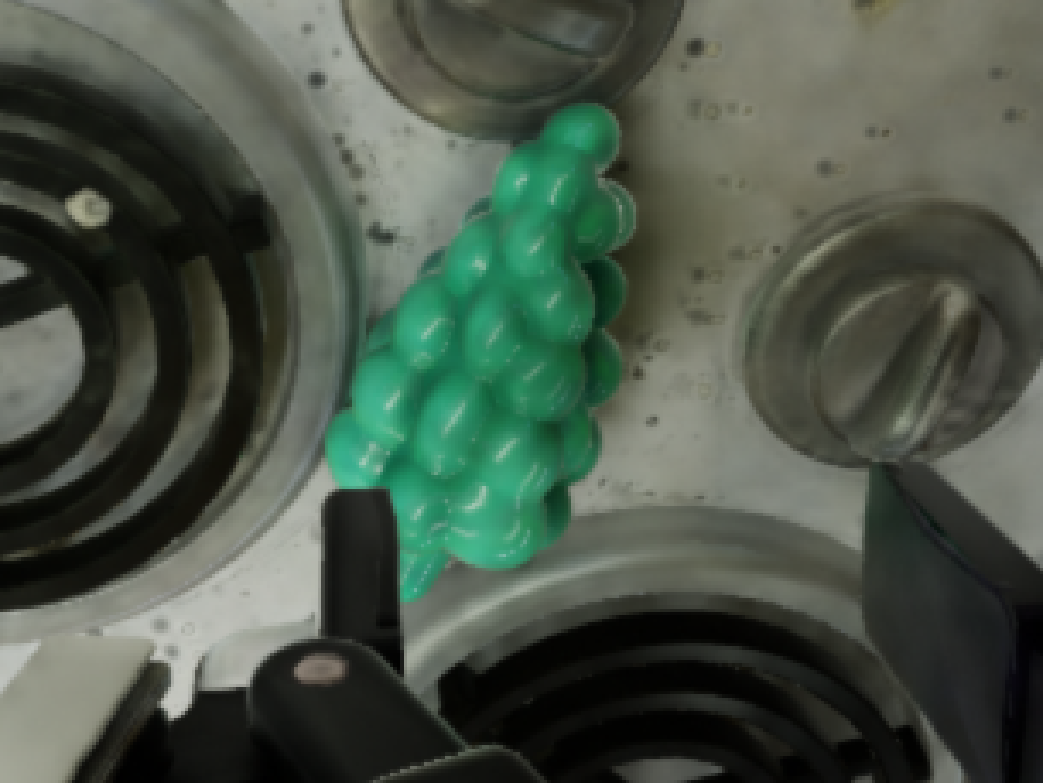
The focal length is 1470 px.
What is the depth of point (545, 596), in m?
0.264
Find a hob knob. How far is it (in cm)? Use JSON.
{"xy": [911, 367], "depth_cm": 24.0}
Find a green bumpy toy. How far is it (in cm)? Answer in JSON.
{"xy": [524, 285], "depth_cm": 21.7}
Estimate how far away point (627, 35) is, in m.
0.225
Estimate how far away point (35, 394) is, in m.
0.245
